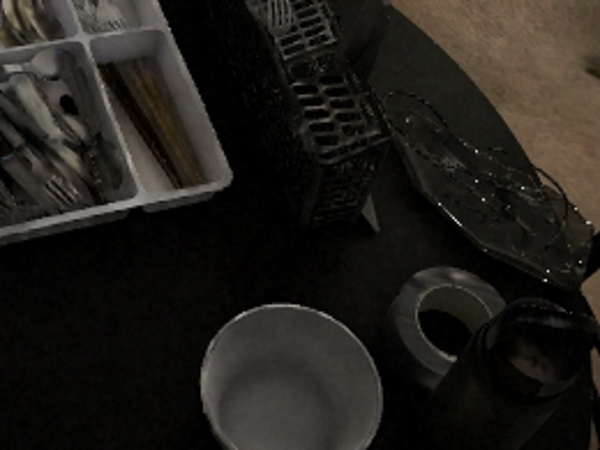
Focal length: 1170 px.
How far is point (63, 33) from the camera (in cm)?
131.5
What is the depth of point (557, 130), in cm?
236.8
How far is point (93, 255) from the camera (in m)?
1.159
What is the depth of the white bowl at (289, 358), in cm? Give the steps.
Physical size ≈ 16.2 cm
Edge pixels: (200, 393), (383, 393)
Size in the image = 383 - 200 = 183 px
Distance from the camera = focal length * physical size / size in the image = 1170 * 16.2 / 183 = 103.6 cm
